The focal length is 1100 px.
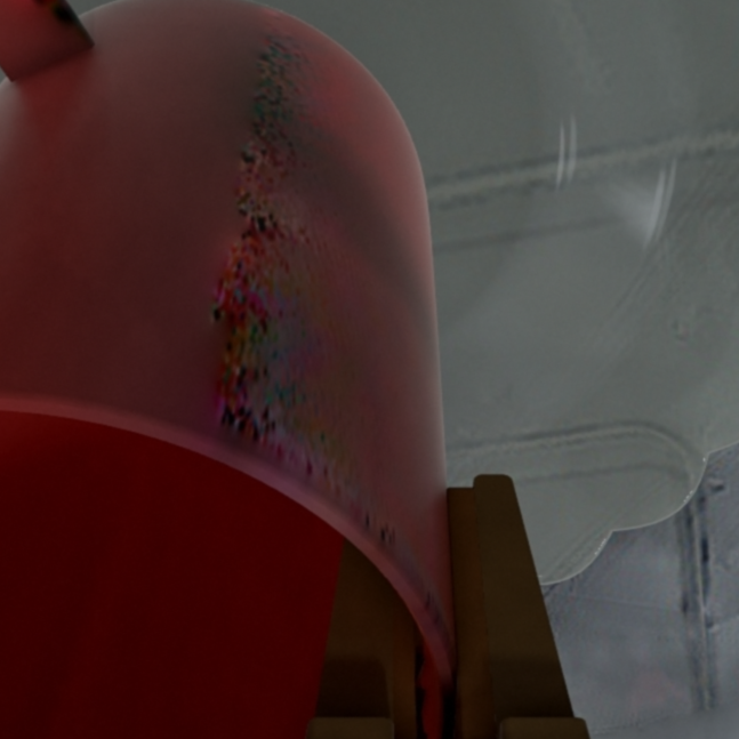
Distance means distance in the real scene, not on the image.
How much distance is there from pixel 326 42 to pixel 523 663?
0.103 m

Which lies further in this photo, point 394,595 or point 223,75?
point 223,75

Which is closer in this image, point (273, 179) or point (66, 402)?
point (66, 402)

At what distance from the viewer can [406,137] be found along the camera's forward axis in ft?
0.562

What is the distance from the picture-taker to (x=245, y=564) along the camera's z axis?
0.168 meters

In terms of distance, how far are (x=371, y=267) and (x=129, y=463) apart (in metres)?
0.079

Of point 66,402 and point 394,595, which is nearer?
point 66,402

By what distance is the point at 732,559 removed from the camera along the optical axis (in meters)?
0.277

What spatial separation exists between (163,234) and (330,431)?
0.026 metres

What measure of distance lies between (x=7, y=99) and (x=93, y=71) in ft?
0.040

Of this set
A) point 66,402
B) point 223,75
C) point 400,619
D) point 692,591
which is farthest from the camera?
point 692,591

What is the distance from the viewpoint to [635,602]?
0.289 m

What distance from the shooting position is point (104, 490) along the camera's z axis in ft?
0.585

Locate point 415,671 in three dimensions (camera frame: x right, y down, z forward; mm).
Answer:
(4, 28, 103)

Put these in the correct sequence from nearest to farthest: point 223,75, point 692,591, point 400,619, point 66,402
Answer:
point 66,402 → point 400,619 → point 223,75 → point 692,591

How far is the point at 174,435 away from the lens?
8.4 cm

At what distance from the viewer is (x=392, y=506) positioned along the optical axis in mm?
96

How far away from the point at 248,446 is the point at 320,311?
0.025 metres

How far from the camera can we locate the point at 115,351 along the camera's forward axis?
0.290ft

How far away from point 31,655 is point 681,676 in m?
0.210

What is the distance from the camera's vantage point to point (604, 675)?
12.05 inches

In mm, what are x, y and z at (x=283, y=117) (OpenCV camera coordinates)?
(-11, -31, 137)

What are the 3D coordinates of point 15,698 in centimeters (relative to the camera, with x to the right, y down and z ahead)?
(-4.7, 4.3, 14.4)
